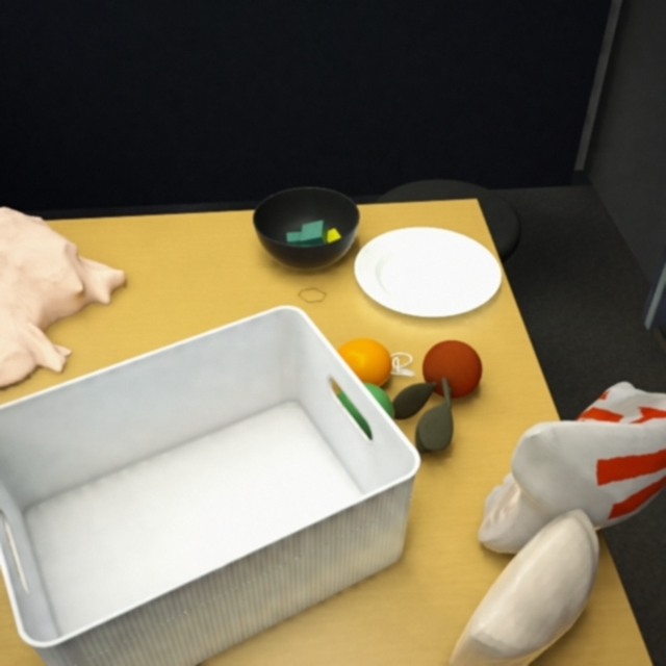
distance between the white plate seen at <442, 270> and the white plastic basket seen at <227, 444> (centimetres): 46.8
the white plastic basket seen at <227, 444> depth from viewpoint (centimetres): 97.1
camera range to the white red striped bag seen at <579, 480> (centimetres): 72.5
